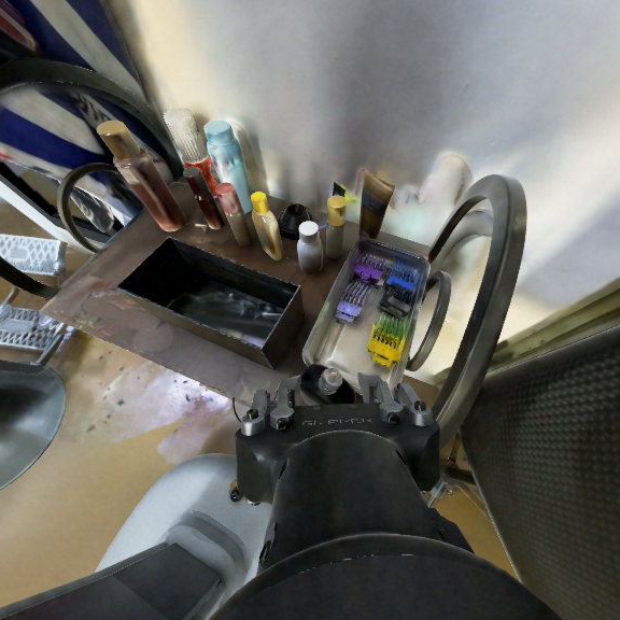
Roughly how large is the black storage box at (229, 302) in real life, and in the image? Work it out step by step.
Real span ≈ 24.5 cm
Edges: (142, 262), (295, 332)
Span in the image = √((295 − 142)² + (332 − 262)²) = 168 px
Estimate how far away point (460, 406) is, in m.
0.188
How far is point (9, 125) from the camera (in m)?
0.333
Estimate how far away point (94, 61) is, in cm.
38.7
